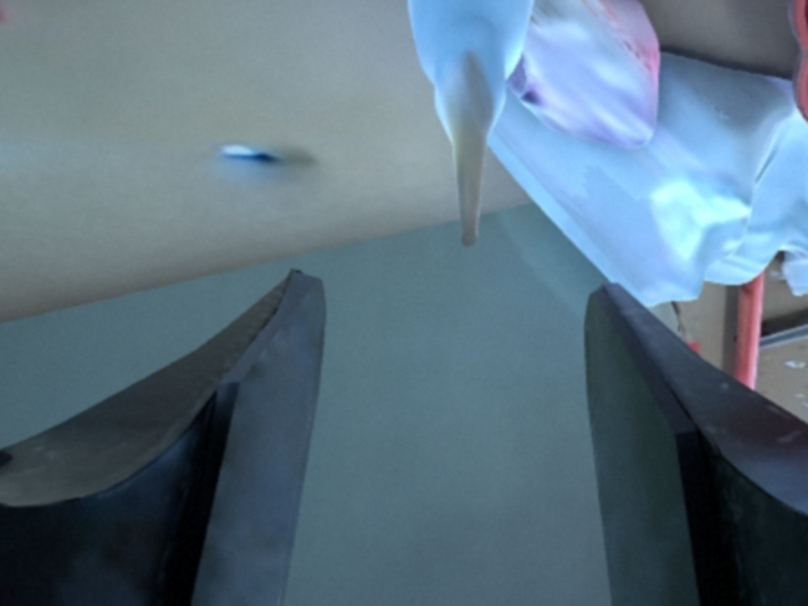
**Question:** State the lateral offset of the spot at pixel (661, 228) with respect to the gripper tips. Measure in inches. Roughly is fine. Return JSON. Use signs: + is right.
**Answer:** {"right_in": 2}

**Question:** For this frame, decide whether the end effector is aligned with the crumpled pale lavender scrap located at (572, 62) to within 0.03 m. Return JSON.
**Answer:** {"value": false}

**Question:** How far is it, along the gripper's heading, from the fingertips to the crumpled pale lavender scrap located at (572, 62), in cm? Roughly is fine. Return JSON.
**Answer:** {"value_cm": 10}

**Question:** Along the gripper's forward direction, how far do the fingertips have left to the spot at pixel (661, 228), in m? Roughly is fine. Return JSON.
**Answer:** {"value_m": 0.07}

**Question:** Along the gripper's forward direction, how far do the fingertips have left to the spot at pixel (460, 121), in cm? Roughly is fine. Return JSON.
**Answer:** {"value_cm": 3}

